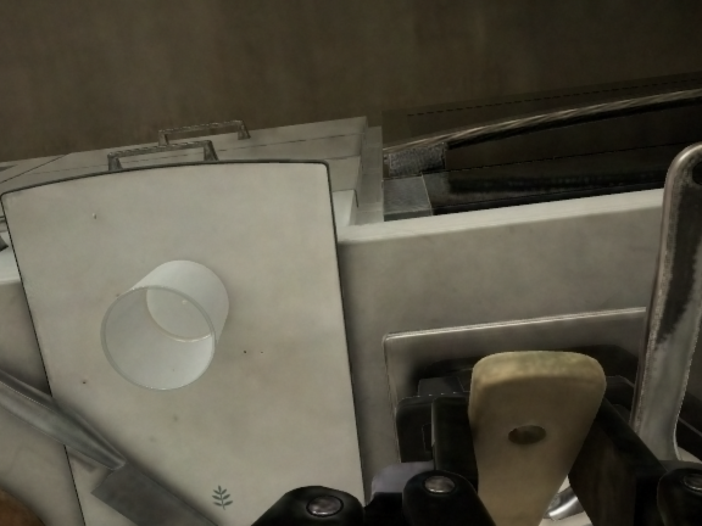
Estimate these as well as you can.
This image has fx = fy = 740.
the knife at (11, 396) depth from viewpoint: 0.513 meters
the knife at (11, 396) distance from the clear plastic cup at (177, 302): 0.135 meters
the clear plastic cup at (177, 302) depth value: 0.498 meters
line length point (350, 289) to point (630, 211): 0.191 meters
measured depth of point (313, 503): 0.116 meters
depth of point (350, 289): 0.503 meters
depth of point (630, 211): 0.478 meters
depth to point (202, 424): 0.530 meters
